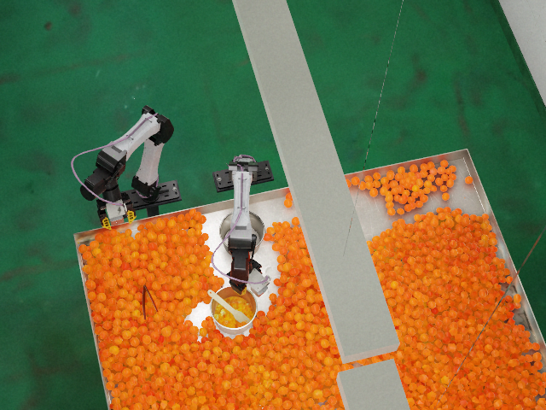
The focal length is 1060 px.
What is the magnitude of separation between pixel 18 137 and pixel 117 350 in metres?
1.701

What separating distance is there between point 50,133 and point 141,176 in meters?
1.370

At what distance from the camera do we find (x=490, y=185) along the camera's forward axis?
4823mm

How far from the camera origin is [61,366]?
14.225 feet

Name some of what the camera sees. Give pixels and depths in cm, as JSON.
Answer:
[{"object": "metal container", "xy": [226, 293], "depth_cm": 356.0}]

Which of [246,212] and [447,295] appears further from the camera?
[447,295]

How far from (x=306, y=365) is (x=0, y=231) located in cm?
176.8

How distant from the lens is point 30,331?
4395mm

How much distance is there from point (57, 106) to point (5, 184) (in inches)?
18.00

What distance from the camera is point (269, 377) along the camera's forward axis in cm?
345.7

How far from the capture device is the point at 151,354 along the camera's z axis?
11.299 ft

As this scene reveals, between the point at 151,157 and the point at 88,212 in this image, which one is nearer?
the point at 151,157

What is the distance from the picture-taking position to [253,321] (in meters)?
3.497

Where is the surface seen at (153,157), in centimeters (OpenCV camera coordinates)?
(-39.8, -15.7, 352.5)

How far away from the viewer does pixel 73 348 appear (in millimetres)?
4373

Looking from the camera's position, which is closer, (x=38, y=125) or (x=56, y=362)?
(x=56, y=362)

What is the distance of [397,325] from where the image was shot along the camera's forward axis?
3505 mm

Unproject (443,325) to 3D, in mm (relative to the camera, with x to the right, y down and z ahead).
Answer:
(572, 406, 3568)
